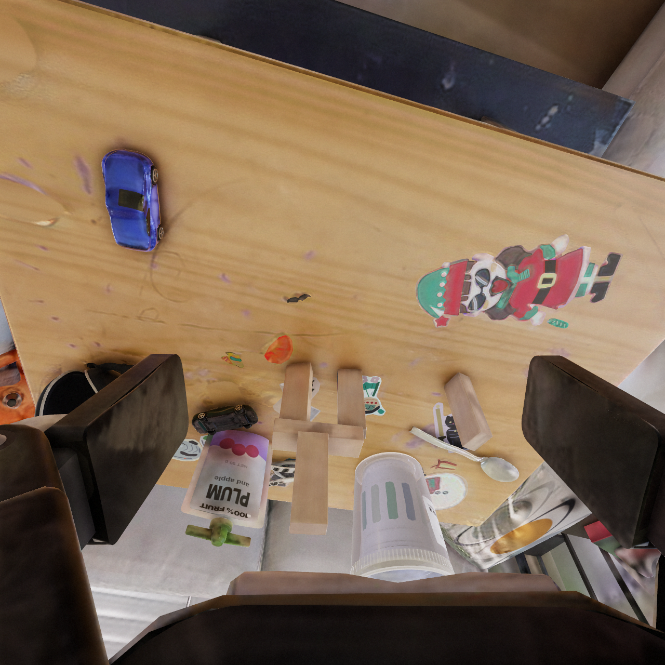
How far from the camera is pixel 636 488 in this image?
2.42 inches

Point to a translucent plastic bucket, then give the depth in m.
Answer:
(404, 529), 0.393 m

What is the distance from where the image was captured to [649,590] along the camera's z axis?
4.371 ft

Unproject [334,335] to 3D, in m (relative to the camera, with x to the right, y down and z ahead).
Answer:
(0.002, 0.003, 0.369)

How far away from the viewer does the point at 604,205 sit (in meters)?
0.292

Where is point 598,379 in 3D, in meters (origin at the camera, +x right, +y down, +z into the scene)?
(0.053, 0.009, 0.077)

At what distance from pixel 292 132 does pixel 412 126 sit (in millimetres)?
81

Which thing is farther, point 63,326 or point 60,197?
point 63,326

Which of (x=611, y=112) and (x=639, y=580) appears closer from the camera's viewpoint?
(x=611, y=112)

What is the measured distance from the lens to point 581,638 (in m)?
0.029

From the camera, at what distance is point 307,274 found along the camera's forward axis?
328 mm

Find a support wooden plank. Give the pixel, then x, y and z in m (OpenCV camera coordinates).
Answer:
(350, 386), at (0.018, 0.052, 0.374)

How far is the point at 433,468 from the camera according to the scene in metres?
0.501

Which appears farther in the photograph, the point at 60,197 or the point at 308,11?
the point at 308,11

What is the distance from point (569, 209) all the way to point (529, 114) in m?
0.567

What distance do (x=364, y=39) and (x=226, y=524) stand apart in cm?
75.5

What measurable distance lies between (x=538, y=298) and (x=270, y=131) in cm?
26.1

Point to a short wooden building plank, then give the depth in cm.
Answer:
(317, 471), 28.3 cm

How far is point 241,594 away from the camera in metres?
0.034

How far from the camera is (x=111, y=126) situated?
0.261m
